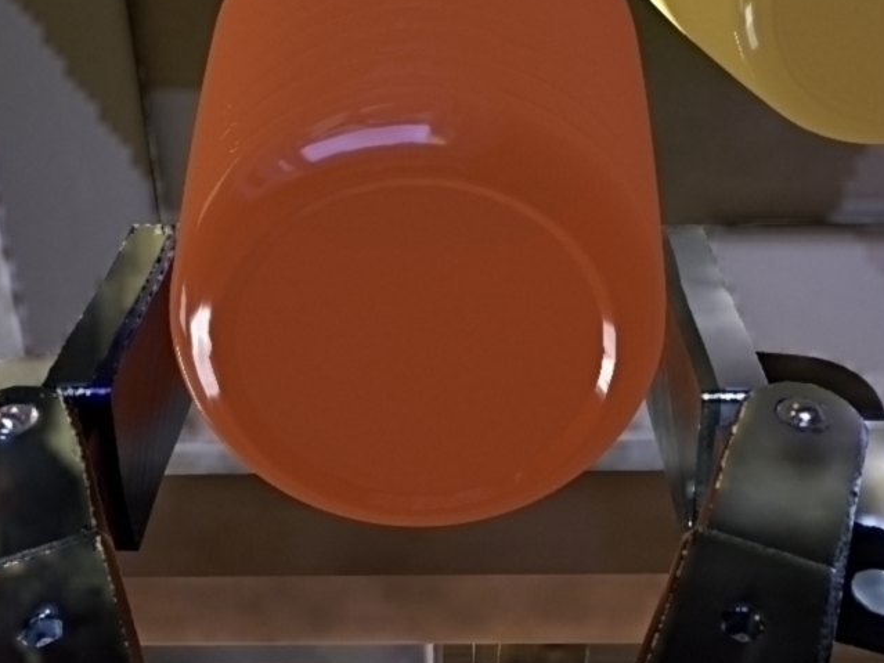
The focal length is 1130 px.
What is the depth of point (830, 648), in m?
0.076
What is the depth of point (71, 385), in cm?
11.2
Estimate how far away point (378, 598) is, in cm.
20.5
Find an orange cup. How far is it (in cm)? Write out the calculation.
Position in the image: (379, 119)
Endpoints: (182, 197), (658, 197)
Size in the image = 658 - 182 = 476 px
Actual size ≈ 5.4 cm
Depth = focal length * actual size / size in the image = 1130 * 5.4 / 476 = 12.8 cm
